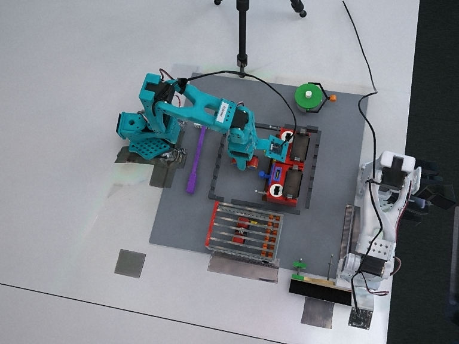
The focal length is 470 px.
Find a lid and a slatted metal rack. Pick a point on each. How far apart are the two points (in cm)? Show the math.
Lid: pixel (314, 94), depth ≈ 100.6 cm
Slatted metal rack: pixel (263, 214), depth ≈ 95.3 cm
Difference across the image ≈ 27.6 cm
Depth difference = 100.6 − 95.3 = 5.3 cm
Distance = √(difference across the image² + depth difference²) = √(27.6² + 5.3²) = 28.1 cm
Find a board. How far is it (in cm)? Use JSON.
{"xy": [326, 289], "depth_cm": 90.8}
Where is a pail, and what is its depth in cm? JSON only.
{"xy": [302, 109], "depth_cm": 101.7}
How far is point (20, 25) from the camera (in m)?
1.187
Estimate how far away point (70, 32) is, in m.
1.166
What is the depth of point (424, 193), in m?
1.058
